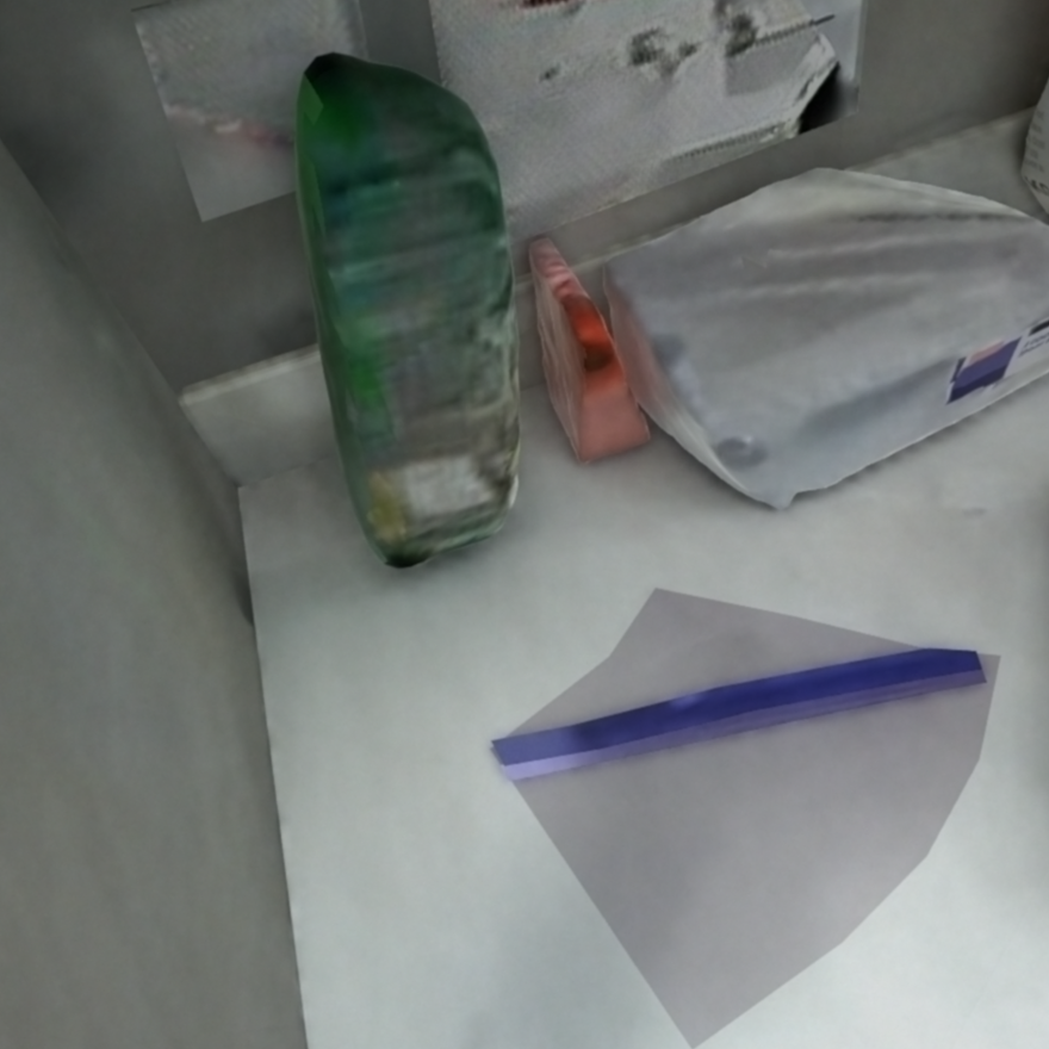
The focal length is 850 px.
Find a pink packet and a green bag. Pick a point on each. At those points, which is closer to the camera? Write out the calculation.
Pink packet: at (560, 304), depth ≈ 54.2 cm
Green bag: at (386, 206), depth ≈ 44.6 cm
Comparison: 44.6 < 54.2
Closer to the camera: green bag
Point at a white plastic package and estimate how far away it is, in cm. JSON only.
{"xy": [970, 299], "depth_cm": 50.8}
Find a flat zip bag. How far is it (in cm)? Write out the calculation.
Pixel: (724, 845)
Edges: (581, 885), (915, 646)
Span in the image = √((915 - 581)² + (885 - 646)²) = 411 px
True span ≈ 23.1 cm
Depth = focal length × true span / span in the image = 850 × 23.1 / 411 = 47.8 cm
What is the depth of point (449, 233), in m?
0.455
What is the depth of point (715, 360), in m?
0.509
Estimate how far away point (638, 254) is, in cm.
58.3
